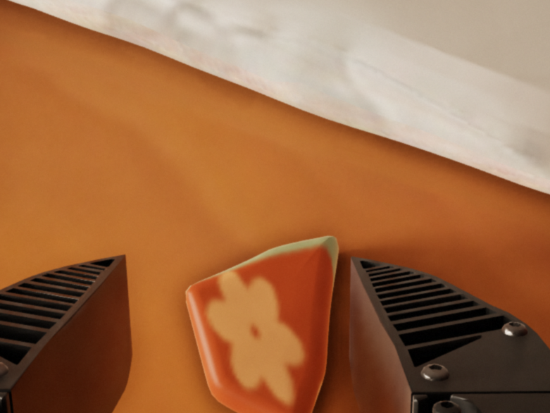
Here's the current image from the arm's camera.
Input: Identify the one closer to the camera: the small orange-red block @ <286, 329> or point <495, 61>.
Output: small orange-red block @ <286, 329>
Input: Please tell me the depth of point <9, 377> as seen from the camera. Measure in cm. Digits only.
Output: 10.5
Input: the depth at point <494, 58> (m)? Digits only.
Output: 0.213
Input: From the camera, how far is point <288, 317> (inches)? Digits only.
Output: 7.2
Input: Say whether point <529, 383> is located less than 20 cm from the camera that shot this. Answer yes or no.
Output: Yes.
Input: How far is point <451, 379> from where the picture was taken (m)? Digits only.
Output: 0.104
